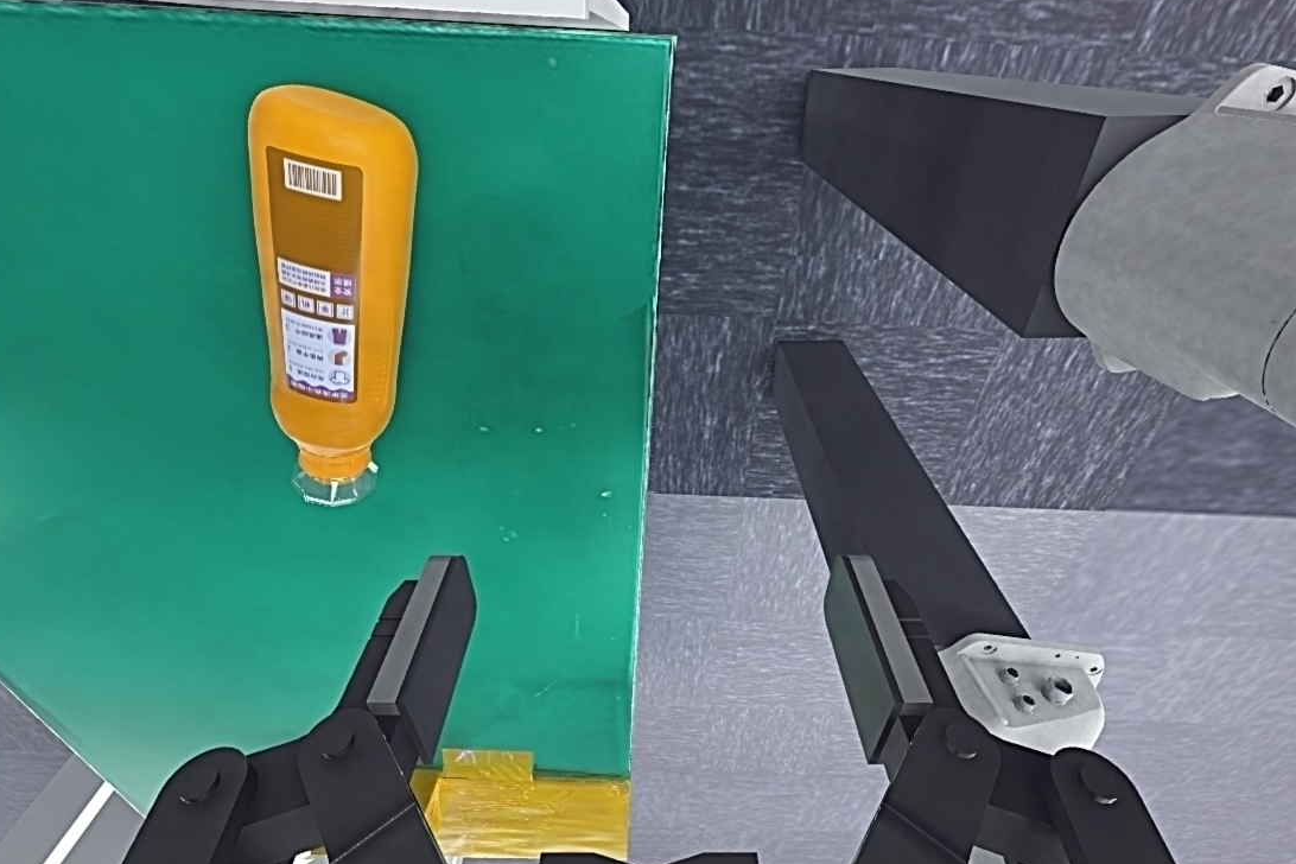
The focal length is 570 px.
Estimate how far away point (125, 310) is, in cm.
43.3
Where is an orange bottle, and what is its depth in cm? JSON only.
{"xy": [345, 253], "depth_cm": 33.7}
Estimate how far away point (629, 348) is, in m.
0.448
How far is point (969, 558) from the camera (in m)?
0.721
